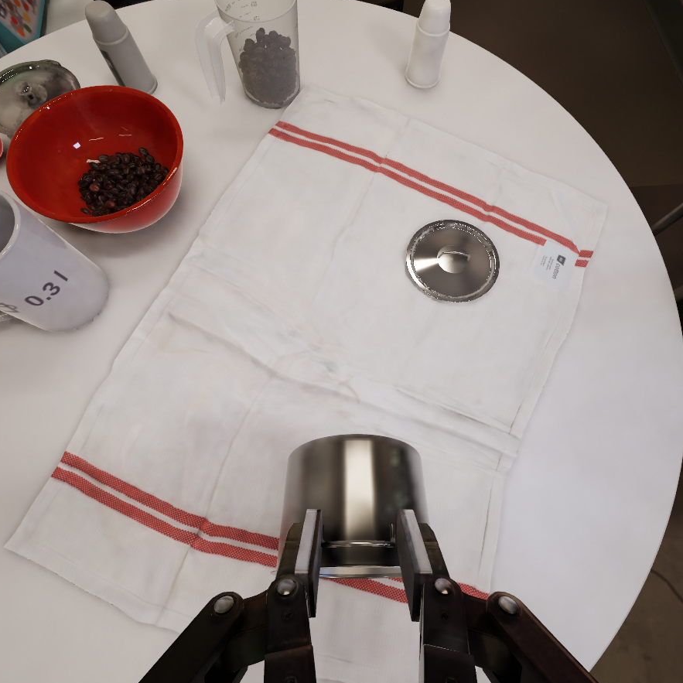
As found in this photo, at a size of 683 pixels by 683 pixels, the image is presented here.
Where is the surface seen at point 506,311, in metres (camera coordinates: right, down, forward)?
(0.172, -0.026, 0.341)

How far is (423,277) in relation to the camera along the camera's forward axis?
35.2 cm

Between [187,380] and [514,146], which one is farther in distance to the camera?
[514,146]

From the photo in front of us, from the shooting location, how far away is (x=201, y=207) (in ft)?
1.272

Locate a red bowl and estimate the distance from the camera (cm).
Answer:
(42,159), 36.0 cm

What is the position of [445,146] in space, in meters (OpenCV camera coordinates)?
(0.125, -0.223, 0.417)

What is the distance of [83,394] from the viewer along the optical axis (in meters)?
0.310

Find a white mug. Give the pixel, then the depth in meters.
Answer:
[43, 287], 0.283 meters

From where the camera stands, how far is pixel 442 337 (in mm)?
331

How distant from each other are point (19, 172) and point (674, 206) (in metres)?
1.923

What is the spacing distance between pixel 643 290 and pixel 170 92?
597 millimetres

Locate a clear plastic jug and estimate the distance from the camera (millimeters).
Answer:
(271,13), 418 millimeters

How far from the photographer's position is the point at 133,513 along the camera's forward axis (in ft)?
0.886

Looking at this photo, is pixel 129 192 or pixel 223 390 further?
pixel 129 192

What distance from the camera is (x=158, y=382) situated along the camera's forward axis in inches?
12.31

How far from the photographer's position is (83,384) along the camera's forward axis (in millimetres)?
314

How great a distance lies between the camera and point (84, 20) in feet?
1.615

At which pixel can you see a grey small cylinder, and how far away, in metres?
(113, 51), 0.402 metres

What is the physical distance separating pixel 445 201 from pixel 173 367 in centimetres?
34.2

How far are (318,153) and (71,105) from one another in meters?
0.250

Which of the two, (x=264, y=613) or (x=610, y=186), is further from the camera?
(x=610, y=186)
